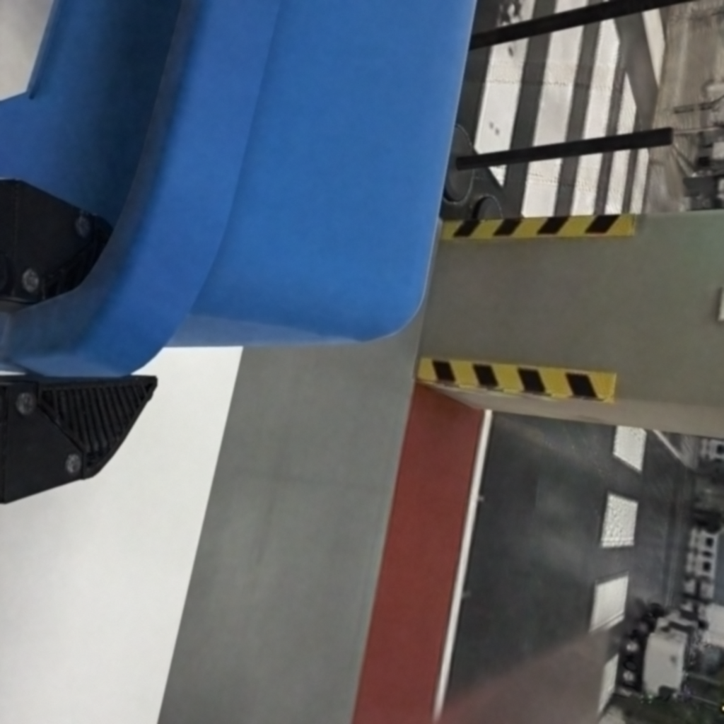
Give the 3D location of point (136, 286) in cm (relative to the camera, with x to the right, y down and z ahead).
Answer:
(-3.1, -1.0, 8.3)

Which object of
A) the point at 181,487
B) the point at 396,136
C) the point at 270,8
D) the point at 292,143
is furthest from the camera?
the point at 181,487

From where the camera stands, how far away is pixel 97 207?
0.28 m

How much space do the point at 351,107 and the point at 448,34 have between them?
0.04m

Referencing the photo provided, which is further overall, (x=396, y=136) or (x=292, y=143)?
(x=396, y=136)

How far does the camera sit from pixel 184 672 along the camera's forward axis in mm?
1684

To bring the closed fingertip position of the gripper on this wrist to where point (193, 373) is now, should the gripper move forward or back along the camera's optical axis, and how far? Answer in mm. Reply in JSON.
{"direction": "forward", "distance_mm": 447}

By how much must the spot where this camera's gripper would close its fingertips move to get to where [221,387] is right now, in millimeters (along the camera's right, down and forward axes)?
(-78, 32, 482)

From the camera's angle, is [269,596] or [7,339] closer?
[7,339]

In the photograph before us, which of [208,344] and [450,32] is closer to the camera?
[450,32]

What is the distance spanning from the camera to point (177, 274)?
8.4cm

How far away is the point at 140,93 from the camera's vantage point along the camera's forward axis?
29.7 cm

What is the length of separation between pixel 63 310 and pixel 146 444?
1.735 ft

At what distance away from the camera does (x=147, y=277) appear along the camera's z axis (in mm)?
83

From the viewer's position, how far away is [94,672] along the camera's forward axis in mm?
567

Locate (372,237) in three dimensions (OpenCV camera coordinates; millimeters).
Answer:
(2, -26, 128)

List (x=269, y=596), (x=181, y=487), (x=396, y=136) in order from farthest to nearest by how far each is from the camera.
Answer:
(x=269, y=596)
(x=181, y=487)
(x=396, y=136)

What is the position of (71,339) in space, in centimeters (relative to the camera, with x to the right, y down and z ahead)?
(-4.4, -0.3, 9.2)

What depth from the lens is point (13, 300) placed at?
12.6 cm

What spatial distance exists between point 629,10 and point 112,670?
193.2cm

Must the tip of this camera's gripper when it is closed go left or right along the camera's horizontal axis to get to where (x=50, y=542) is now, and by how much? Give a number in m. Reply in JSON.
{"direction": "left", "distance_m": 0.190}

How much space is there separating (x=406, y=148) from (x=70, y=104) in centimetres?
21.6

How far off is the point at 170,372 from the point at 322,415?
4.966 ft

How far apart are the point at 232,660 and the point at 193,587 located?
0.32m

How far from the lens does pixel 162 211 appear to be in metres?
0.08

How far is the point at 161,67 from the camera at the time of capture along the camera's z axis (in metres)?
0.30

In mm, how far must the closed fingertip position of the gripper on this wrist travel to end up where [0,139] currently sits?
144
